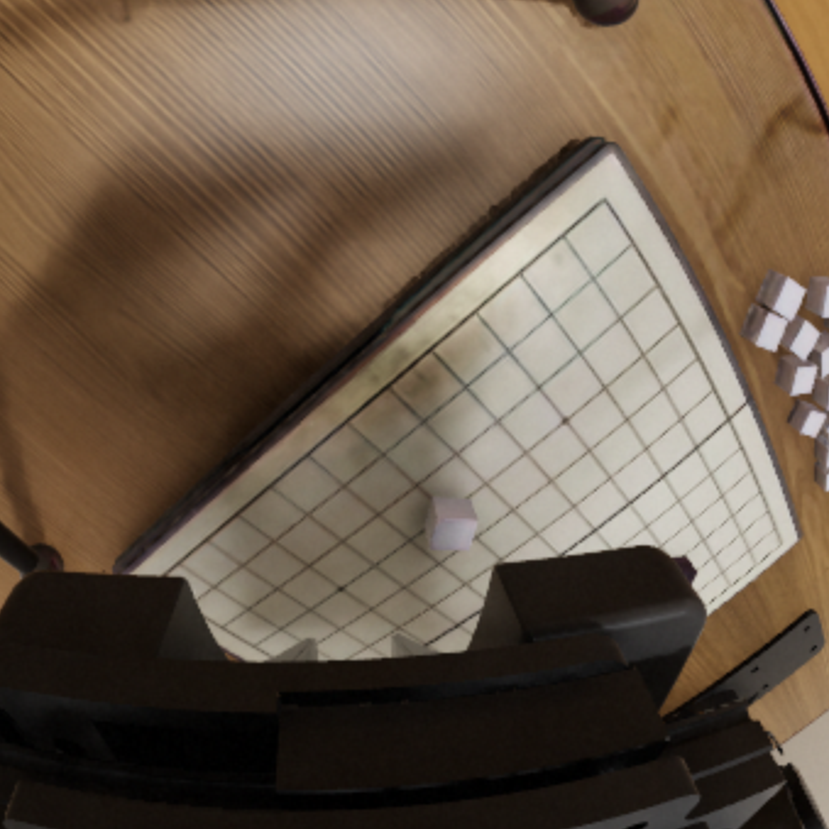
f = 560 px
The alignment correction needed for the spot at (539, 221) in the end effector's frame is 4 cm right and 12 cm up.
Pointing the fingers straight at the spot at (140, 3) calls for a shift of 5 cm left and 17 cm up.
To point right at the spot at (42, 522), I need to shift 11 cm left and 2 cm up.
Projected onto the approach axis, the distance from the fingertips to the spot at (42, 522) comes to 3 cm.
The distance between the lens and the spot at (140, 3) is 10 cm.
Relative to the camera, the spot at (539, 221) sits at a depth of 12 cm.
